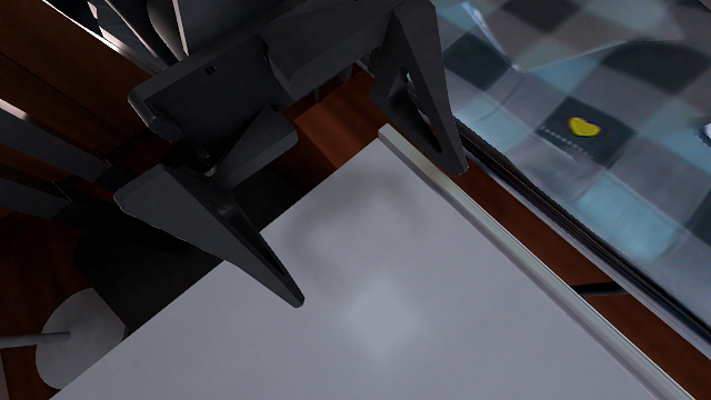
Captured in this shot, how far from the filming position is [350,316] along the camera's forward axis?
0.27m

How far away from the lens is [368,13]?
10.9cm

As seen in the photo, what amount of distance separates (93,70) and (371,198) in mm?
1302

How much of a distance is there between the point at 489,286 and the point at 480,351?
0.06 meters

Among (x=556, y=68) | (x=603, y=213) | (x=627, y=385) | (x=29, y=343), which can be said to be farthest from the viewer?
(x=29, y=343)

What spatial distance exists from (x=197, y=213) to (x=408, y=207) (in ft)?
0.80

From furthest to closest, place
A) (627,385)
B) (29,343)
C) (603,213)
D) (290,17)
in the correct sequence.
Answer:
(29,343), (603,213), (627,385), (290,17)

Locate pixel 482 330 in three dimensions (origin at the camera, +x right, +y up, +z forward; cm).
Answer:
(12.3, -12.6, 25.6)

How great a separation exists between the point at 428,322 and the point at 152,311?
0.85m

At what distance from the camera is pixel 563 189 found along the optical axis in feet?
1.25

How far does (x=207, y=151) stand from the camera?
0.457 feet

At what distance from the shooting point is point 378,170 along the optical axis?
330mm

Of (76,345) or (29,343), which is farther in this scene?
(76,345)

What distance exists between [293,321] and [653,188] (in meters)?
0.51

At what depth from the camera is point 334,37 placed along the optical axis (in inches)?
4.17

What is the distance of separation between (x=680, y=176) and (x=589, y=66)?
222 mm

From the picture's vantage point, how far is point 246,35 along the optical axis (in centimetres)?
10.2

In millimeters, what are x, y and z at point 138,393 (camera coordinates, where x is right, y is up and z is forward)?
(-215, -192, 263)

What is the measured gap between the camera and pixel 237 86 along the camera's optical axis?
12.0cm

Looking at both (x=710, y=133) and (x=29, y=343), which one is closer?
(x=710, y=133)

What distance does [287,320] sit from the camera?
276 millimetres

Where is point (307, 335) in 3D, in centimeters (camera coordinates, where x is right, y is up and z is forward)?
(-4.9, -13.7, 26.9)

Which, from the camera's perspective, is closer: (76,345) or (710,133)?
(710,133)
